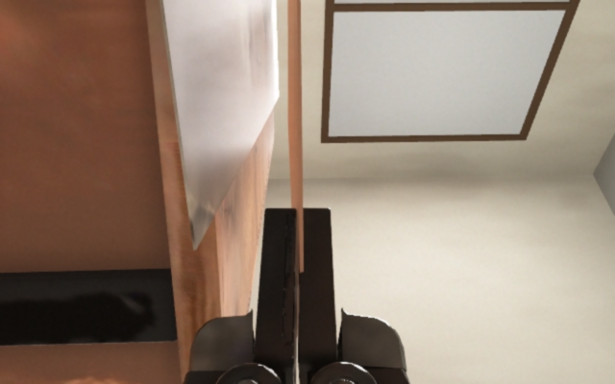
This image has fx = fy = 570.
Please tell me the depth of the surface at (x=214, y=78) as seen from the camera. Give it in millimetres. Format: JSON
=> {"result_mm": 199}
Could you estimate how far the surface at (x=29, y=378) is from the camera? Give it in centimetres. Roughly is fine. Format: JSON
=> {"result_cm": 24}
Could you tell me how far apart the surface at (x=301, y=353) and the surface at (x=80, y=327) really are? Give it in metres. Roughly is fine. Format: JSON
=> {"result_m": 0.16}
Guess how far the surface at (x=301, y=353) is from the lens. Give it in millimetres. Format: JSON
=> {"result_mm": 99}
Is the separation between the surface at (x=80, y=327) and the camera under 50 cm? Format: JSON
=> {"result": true}
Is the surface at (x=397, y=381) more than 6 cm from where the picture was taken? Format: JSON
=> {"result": true}
